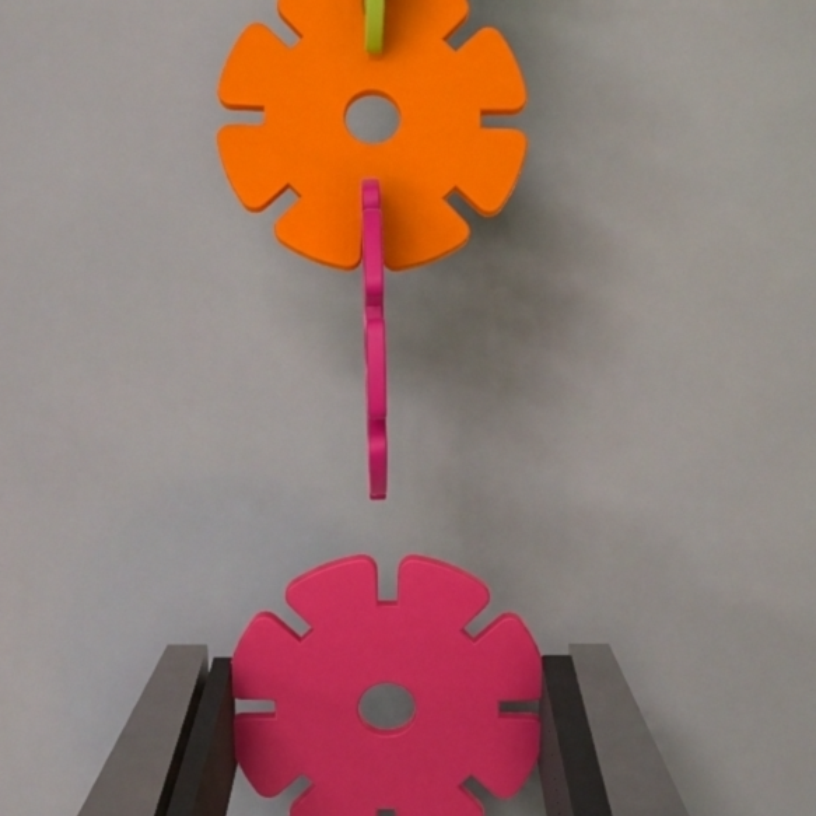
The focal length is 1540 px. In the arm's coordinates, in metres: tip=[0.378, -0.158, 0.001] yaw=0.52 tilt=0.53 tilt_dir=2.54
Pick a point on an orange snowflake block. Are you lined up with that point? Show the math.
Orange snowflake block: pixel (435, 93)
Going straight down, the gripper lands at: (467, 717)
Offset right in the picture ≈ 0.007 m (measured parallel to the ground, though from here the point appears left of the landing spot)
Offset up in the picture ≈ 0.064 m
Picture right, in the arm's axes = (cos(yaw), sin(yaw)) = (cos(0.52), sin(0.52)) = (0.868, 0.497)
Picture up, in the arm's axes = (-sin(yaw), cos(yaw)) = (-0.497, 0.868)
Move = offset right × picture right + offset up × picture up = 0.007 × (0.868, 0.497) + 0.064 × (-0.497, 0.868) = (-0.026, 0.059) m
Goal = tip + move = (0.378, -0.158) + (-0.026, 0.059) = (0.352, -0.099) m
Distance to move = √((-0.026)² + 0.059²) = 0.064 m
Lined up (within 0.02 m)? 0.064 ≥ 0.02, so no
